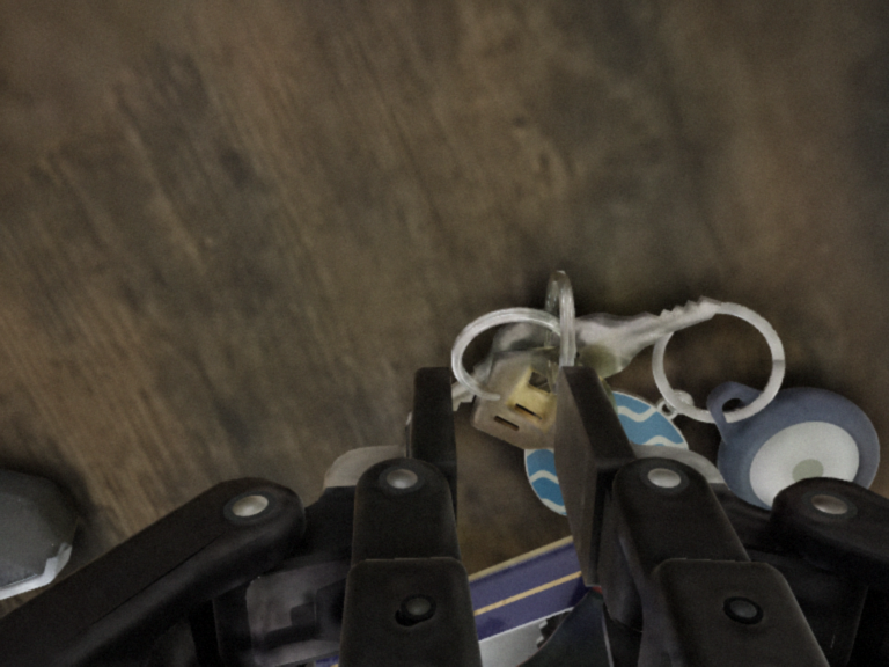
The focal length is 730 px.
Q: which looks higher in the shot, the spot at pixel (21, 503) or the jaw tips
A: the jaw tips
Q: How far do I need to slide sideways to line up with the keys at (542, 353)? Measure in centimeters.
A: 1.2 cm right
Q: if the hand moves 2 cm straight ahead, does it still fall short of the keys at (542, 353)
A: yes
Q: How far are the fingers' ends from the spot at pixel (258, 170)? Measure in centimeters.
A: 8.6 cm
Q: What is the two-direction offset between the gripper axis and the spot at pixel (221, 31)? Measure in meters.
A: 0.062 m left / 0.070 m up
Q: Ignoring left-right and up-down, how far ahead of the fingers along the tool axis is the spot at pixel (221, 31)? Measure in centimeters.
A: 5.2 cm
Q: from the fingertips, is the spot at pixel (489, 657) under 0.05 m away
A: no
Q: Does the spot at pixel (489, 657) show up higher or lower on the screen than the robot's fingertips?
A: lower
